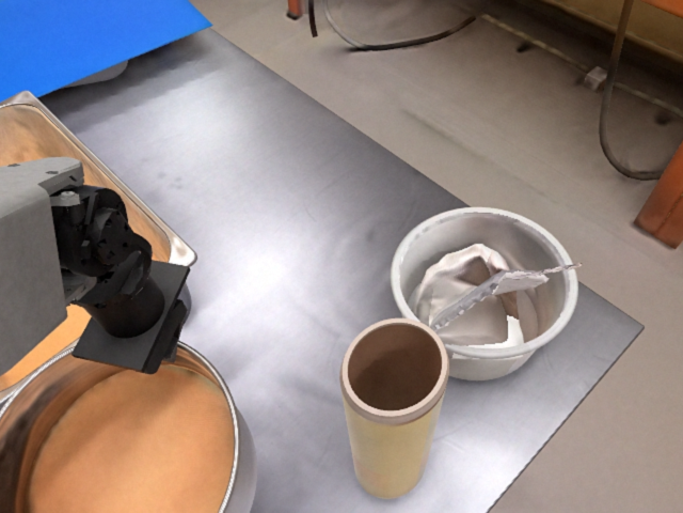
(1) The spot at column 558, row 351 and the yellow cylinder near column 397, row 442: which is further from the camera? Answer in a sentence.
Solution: Depth comparison of the spot at column 558, row 351 and the yellow cylinder near column 397, row 442: the farther is the spot at column 558, row 351.
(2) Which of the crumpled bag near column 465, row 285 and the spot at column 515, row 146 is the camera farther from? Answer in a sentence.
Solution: Between the crumpled bag near column 465, row 285 and the spot at column 515, row 146, the one lying at greater depth is the spot at column 515, row 146.
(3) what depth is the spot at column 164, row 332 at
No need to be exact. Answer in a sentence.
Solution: The spot at column 164, row 332 lies at roughly 48 centimetres from the camera.
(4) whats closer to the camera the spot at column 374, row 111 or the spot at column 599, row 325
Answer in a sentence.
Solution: Of the spot at column 374, row 111 and the spot at column 599, row 325, the lower depth value goes to the spot at column 599, row 325.
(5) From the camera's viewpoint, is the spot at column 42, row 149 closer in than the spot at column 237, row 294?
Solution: no
